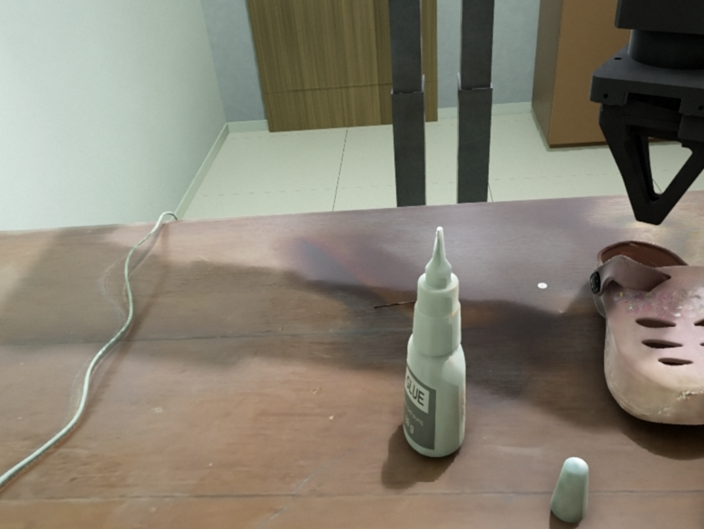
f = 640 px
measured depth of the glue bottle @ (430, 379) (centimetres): 31.7
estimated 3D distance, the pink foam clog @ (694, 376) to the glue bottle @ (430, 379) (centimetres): 13.2
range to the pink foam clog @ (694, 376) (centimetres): 32.1
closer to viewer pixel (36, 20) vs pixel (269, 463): pixel (269, 463)
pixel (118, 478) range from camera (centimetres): 34.7
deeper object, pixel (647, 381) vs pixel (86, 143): pixel (86, 143)
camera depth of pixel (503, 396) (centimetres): 37.4
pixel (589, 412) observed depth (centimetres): 35.9
